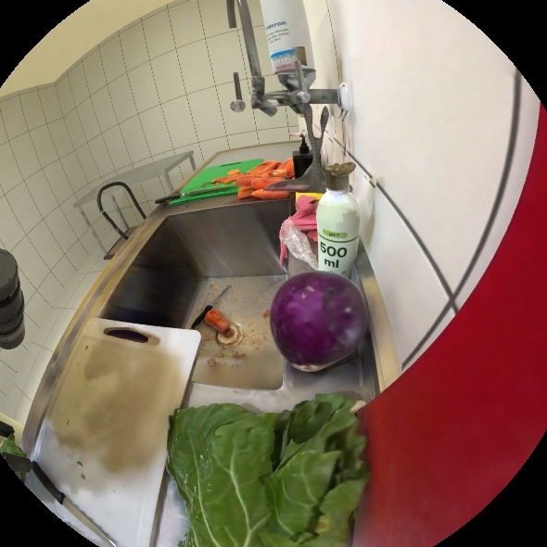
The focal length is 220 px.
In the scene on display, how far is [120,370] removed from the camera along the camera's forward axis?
0.267m

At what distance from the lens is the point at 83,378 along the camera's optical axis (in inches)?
9.93

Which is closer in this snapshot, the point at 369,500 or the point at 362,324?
the point at 369,500

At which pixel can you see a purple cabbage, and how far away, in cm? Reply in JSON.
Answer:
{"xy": [335, 311], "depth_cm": 20.3}

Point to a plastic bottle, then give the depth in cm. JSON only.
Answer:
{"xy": [331, 258], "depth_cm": 27.8}

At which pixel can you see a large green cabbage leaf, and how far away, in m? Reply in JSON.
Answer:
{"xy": [300, 427], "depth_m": 0.182}

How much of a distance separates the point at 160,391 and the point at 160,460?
0.316ft

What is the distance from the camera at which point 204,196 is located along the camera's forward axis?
707mm

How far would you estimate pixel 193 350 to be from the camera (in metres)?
0.289

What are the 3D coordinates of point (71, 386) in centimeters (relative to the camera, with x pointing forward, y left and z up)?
(23.9, 35.2, -20.1)

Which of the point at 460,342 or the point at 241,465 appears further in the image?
the point at 241,465

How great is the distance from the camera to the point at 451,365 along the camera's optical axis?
69 mm

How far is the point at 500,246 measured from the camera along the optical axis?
0.148 feet

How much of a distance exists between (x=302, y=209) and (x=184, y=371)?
1.297 feet

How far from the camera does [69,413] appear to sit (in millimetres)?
200

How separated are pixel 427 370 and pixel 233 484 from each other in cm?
19.2

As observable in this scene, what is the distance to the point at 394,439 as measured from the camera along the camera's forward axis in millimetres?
105

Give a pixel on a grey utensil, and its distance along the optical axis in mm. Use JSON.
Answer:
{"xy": [311, 174], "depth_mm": 311}

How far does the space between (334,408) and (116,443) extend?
286 millimetres

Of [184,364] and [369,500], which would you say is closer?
[369,500]

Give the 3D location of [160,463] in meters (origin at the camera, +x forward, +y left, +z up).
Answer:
(0.171, 0.131, -0.226)

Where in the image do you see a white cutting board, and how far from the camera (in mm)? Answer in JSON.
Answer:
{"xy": [94, 434], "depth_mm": 185}
